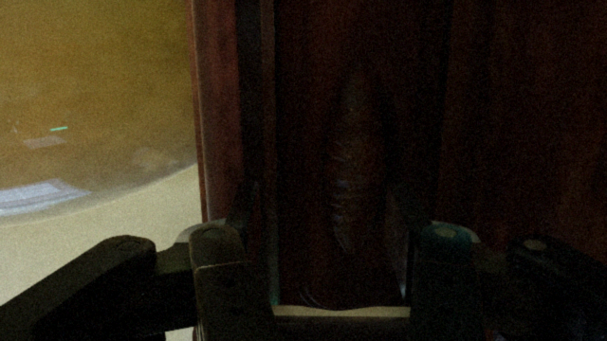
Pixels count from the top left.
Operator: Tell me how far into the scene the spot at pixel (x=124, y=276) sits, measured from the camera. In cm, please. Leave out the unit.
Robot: 10.7
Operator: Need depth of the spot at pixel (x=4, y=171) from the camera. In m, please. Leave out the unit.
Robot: 0.316
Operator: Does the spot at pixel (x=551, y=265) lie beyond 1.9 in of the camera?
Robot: yep
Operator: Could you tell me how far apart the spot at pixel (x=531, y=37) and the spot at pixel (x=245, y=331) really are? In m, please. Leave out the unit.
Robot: 0.156
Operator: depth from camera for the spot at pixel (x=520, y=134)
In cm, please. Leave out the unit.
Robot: 19.2
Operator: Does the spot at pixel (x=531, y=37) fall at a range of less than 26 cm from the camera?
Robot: yep
